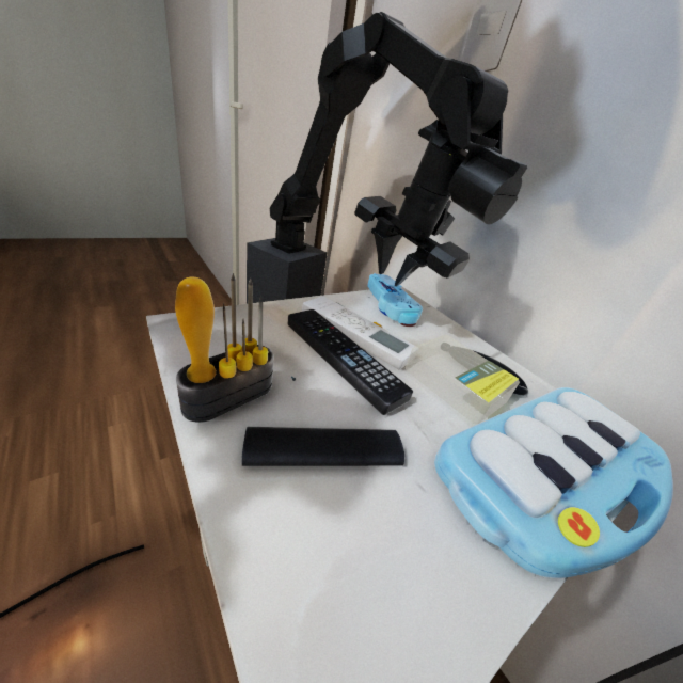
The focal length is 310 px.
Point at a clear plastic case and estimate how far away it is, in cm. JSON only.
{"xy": [445, 369], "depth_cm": 38.8}
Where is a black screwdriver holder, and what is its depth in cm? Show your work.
Position in the image: (207, 400)
Opposite edges: (179, 399), (272, 367)
Apparent size = sqrt((272 - 179)**2 + (399 - 367)**2) = 98 px
Actual size ~ 9.3 cm
Distance from the camera = focal length * actual size / apparent size = 310 * 9.3 / 98 = 29.4 cm
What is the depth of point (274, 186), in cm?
110.4
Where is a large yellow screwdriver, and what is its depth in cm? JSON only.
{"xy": [194, 331], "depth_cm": 25.4}
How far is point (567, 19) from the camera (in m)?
0.426
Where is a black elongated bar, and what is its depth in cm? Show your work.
Position in the image: (335, 449)
Opposite edges: (243, 446), (403, 446)
Apparent size = 403 - 243 = 160 px
Actual size ~ 15.1 cm
Distance from the camera = focal length * actual size / apparent size = 310 * 15.1 / 160 = 29.3 cm
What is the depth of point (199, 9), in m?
1.522
